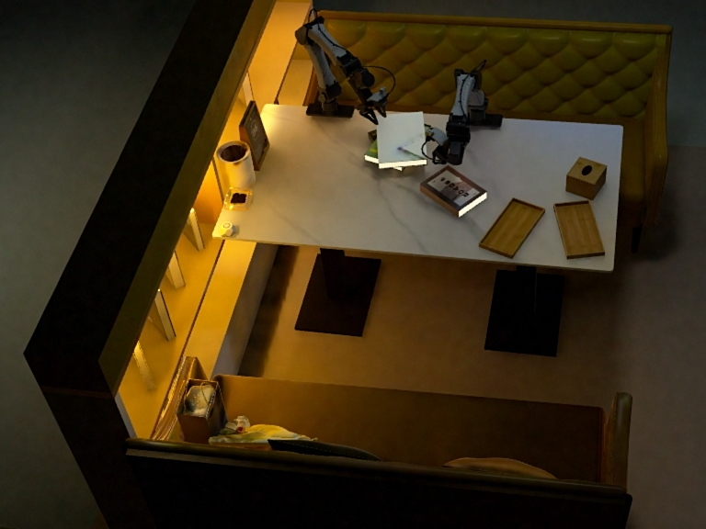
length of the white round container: 0.2 meters.
